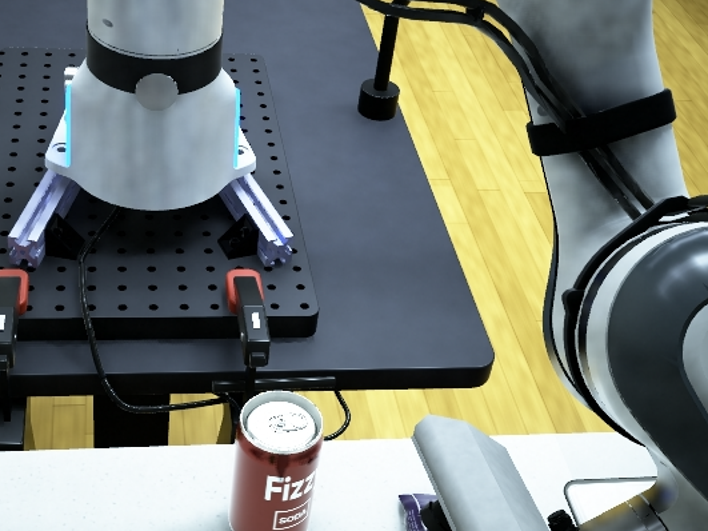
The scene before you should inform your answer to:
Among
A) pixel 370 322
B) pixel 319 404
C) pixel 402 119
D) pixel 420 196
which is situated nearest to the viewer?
pixel 370 322

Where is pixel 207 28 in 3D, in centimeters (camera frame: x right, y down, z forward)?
(-11.7, -18.9, 91.2)

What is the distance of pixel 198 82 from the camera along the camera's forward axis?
0.933 metres

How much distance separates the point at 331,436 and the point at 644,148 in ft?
1.555

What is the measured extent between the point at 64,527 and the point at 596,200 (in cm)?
43.0

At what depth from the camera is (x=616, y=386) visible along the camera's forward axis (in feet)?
1.434

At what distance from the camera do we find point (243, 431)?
712 millimetres

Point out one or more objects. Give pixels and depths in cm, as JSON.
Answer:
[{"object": "drink can", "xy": [286, 434], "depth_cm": 71.9}]

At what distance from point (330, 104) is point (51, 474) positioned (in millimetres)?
625

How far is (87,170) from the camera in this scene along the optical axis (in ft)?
3.205

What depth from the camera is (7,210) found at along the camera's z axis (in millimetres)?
1023

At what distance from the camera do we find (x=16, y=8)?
4.542 ft

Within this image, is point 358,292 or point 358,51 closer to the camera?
point 358,292

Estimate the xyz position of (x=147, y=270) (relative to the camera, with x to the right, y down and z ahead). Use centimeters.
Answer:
(-17.8, 0.4, 98.2)

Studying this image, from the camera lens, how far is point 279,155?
115.2cm

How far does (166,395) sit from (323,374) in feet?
1.003

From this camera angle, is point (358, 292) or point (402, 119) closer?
point (358, 292)

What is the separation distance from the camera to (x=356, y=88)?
1.332 metres
